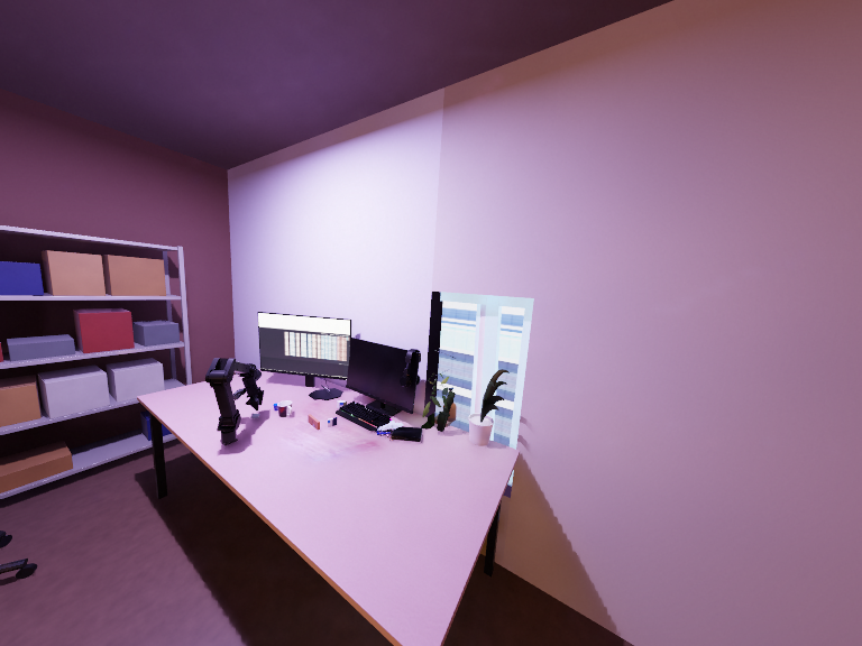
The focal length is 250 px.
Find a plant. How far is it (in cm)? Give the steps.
Pixel: (478, 437)
Edges: (473, 444), (501, 369)
Span in pixels = √((501 − 473)² + (444 − 369)²) = 80 px
Actual span ≈ 44.5 cm
Distance from the camera = focal length × actual span / span in pixels = 250 × 44.5 / 80 = 139.1 cm
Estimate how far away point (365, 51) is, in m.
1.23
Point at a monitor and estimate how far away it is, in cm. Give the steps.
Pixel: (293, 353)
Edges: (300, 375), (305, 315)
Span in pixels = √((305 − 300)² + (375 − 315)²) = 60 px
Actual span ≈ 47.5 cm
Distance from the camera = focal length × actual span / span in pixels = 250 × 47.5 / 60 = 197.9 cm
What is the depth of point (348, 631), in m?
1.17
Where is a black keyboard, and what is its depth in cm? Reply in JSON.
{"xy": [370, 416], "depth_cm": 157.0}
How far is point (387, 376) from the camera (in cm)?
161.2
